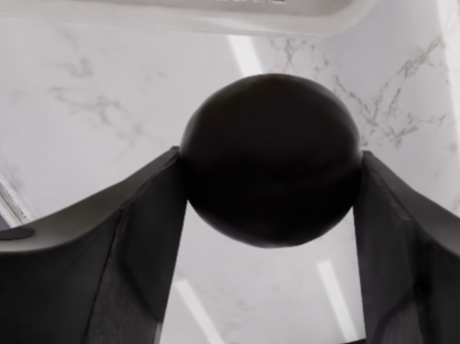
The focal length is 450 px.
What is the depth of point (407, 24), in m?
0.343
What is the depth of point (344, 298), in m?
0.478
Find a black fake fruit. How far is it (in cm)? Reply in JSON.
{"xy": [259, 167], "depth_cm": 12.2}
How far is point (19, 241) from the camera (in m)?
0.071
